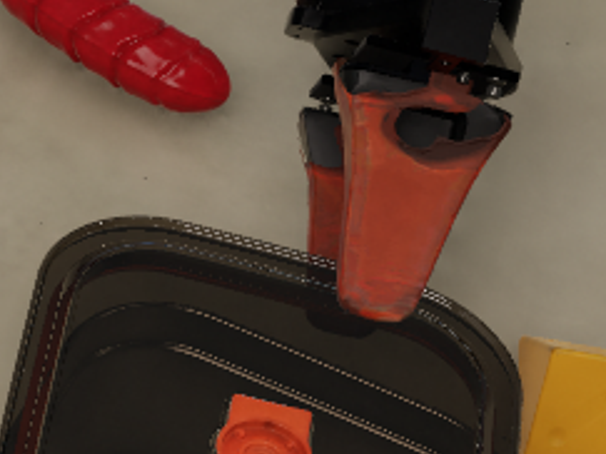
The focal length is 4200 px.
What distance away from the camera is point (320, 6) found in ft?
4.278

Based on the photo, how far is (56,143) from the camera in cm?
145.3

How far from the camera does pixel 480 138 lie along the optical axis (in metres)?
1.268

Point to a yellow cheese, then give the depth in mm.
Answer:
[574,422], 1378 mm

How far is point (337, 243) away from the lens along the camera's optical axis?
133.4 cm

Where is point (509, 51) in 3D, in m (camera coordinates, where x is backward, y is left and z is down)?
(-1.288, -0.064, -0.054)

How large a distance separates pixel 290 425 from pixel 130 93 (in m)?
0.246

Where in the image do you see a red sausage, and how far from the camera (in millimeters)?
[133,58], 1463 millimeters

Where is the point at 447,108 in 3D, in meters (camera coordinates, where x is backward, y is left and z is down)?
(-1.266, -0.044, -0.036)

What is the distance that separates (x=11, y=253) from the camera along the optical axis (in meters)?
1.405

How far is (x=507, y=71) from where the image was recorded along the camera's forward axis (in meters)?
1.265

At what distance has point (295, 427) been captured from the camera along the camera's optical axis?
126.0cm

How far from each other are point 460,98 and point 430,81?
0.035 feet

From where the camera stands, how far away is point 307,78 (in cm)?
151.5
